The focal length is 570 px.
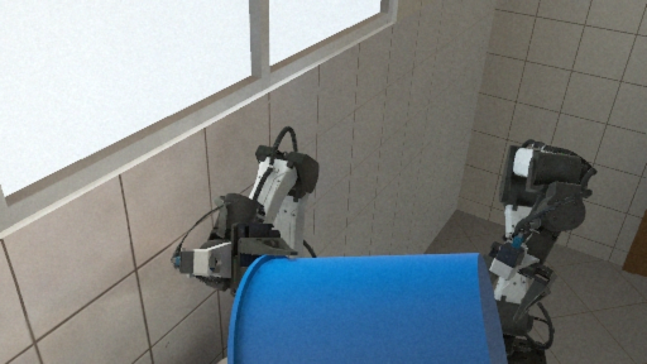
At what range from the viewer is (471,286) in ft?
1.99

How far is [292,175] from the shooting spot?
1.02 m

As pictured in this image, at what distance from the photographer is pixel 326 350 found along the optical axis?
608mm

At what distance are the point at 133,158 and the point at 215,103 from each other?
213mm

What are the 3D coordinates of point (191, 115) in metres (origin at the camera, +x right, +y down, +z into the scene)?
(-0.243, -0.122, 1.055)

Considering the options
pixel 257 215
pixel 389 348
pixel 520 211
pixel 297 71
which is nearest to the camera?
pixel 389 348

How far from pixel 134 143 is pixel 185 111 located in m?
0.14

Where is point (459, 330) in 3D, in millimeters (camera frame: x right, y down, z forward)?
(138, 151, 581)

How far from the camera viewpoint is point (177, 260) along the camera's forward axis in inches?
29.46

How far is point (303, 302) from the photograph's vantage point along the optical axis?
2.114 ft

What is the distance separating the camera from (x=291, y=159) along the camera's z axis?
3.330 ft

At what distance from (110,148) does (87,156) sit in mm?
38

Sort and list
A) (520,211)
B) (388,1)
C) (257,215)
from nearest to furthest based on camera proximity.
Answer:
(257,215) → (520,211) → (388,1)

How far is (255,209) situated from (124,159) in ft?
0.79

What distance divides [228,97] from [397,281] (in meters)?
0.63

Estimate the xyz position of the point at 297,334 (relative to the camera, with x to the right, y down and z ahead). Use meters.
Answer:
(-0.028, 0.166, 0.623)

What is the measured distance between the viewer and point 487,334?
58.7cm

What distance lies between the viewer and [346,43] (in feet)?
4.90

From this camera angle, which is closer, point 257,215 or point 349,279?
point 349,279

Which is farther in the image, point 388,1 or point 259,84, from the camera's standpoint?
point 388,1

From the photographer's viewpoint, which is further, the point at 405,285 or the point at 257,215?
the point at 257,215

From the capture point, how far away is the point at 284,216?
112.7cm

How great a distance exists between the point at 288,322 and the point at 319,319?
35mm
